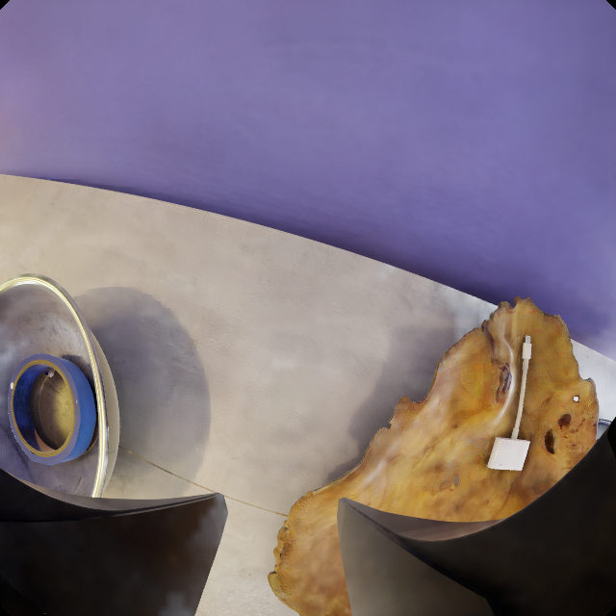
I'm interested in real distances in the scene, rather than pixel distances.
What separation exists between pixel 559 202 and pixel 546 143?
5.2cm

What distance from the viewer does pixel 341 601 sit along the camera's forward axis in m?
0.13

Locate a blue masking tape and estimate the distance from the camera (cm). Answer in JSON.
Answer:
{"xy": [19, 408], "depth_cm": 16.3}

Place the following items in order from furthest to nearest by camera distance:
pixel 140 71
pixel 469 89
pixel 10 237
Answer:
pixel 10 237, pixel 140 71, pixel 469 89

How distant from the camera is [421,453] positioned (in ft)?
0.61

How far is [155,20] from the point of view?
9.3cm

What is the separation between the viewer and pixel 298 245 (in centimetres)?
25.1

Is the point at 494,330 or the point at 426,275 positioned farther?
the point at 426,275

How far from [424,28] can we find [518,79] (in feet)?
0.17

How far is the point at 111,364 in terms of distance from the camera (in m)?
0.21

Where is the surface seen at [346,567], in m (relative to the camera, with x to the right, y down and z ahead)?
(0.011, 0.078, 0.064)

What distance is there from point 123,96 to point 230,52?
0.10 m

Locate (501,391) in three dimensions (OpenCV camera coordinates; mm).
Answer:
(143, 61, 180)

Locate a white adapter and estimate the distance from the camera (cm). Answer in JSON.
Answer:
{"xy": [510, 453], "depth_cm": 18.3}

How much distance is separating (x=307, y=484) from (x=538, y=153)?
269 mm

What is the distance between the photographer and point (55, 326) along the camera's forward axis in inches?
7.52

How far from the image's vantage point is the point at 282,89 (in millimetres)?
138

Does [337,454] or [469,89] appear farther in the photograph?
[337,454]

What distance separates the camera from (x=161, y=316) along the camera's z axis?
0.22 metres
